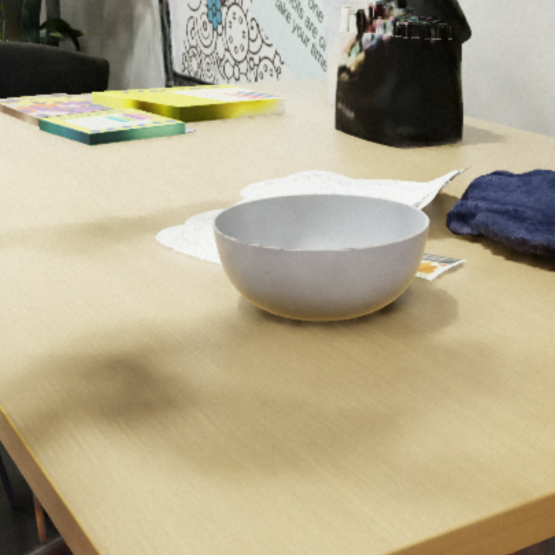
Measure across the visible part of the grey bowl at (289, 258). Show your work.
Physical span: about 15.5 cm
Opposite edges: (219, 256), (423, 256)
Apparent span = 423 - 219 = 204 px
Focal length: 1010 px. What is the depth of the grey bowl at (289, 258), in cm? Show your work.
Depth = focal length * physical span / apparent span = 1010 * 15.5 / 204 = 76.7 cm
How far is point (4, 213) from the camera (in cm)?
105.0
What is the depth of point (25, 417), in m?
0.617
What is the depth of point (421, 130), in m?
1.397
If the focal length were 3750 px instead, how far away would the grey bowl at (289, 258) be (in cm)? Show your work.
Depth = focal length * physical span / apparent span = 3750 * 15.5 / 204 = 284.9 cm
